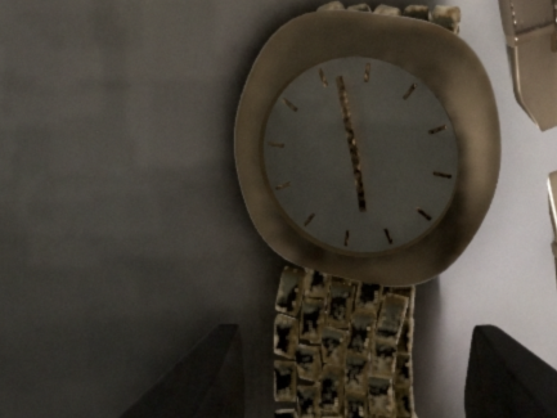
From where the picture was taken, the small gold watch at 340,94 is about 8 cm away.
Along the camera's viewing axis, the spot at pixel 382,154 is 8 cm out.
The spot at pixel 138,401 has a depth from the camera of 7 cm.
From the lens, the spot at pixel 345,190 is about 8 cm away.
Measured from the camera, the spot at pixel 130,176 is 9 cm away.
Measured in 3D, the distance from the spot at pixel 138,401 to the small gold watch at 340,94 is 4 cm.
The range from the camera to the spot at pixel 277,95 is 8 cm.
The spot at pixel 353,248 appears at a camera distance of 8 cm.
